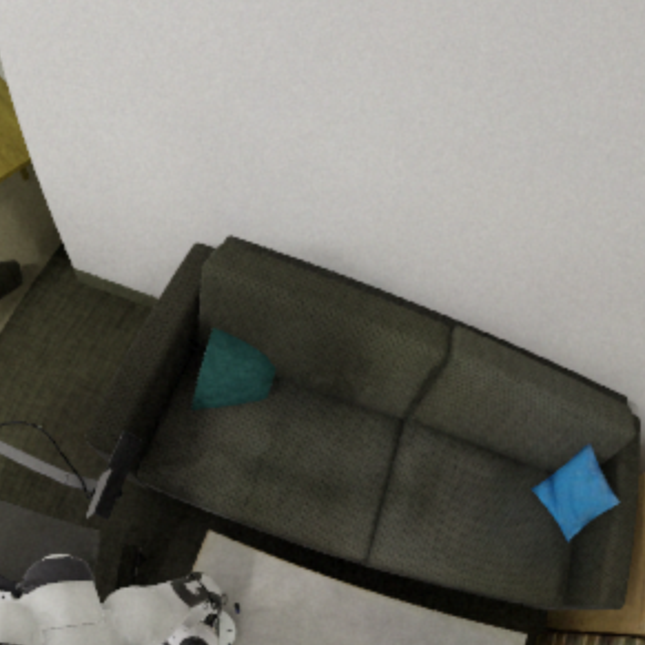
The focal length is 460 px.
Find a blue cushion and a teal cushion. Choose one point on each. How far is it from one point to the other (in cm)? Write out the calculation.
Blue cushion: at (588, 493), depth ≈ 143.5 cm
Teal cushion: at (229, 360), depth ≈ 140.1 cm
Offset in the image plane ≈ 128.3 cm
Depth offset = 143.5 - 140.1 = 3.4 cm
Distance = sqrt(offset in the image plane^2 + depth offset^2) = sqrt(128.3^2 + 3.4^2) = 128.3 cm
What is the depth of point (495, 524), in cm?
150.2
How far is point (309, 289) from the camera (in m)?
1.314
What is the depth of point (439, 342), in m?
1.345
